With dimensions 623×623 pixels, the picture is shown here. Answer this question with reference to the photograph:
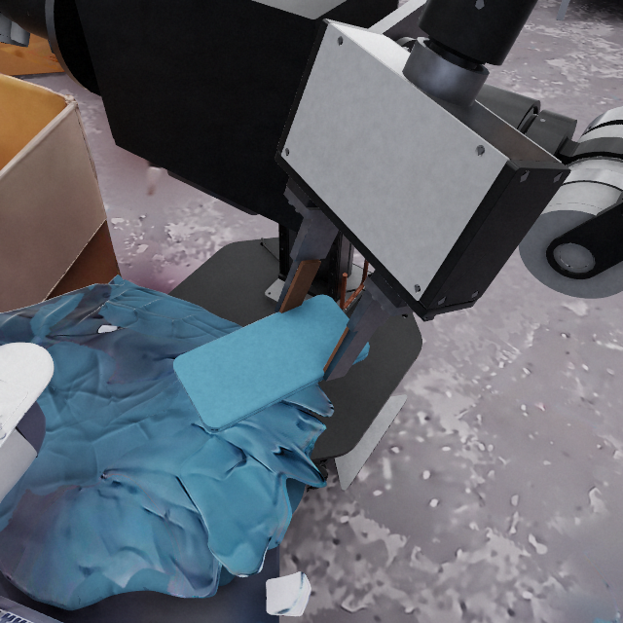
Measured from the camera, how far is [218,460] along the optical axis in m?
0.543

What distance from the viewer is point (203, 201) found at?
1.938m

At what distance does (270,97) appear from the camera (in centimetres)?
56.9

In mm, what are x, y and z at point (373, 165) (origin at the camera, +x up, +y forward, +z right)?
(72, 279, 31)

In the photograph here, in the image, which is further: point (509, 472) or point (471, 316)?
point (471, 316)

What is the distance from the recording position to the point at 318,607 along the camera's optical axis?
1127 mm

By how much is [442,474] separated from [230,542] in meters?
0.916

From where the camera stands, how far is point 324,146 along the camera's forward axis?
0.304 metres

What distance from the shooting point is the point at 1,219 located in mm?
932

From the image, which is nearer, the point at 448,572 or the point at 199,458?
the point at 199,458

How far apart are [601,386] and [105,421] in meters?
1.333

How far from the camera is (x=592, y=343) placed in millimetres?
1575

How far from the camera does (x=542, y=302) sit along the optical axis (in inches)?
65.75

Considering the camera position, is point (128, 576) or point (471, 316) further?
point (471, 316)

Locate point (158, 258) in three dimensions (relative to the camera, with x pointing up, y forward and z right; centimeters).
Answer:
(16.5, 175.4, -47.6)

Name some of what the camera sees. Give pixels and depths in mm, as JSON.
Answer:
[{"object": "blue rounded rectangle", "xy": [291, 351], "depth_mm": 361}]

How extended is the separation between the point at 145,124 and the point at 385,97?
53.2 centimetres

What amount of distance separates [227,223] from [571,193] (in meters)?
1.498
